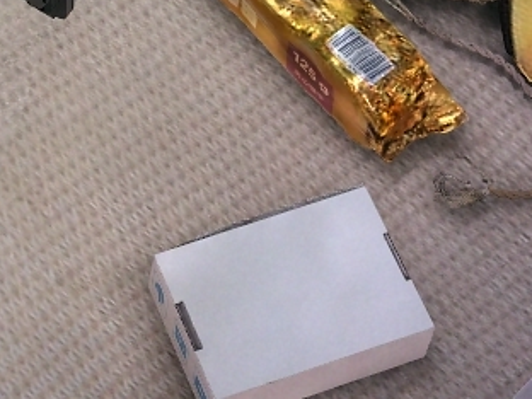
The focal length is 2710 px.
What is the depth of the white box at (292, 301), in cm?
149.9
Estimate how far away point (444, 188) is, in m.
1.559
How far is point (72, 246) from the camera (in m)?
1.545
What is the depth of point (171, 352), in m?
1.512
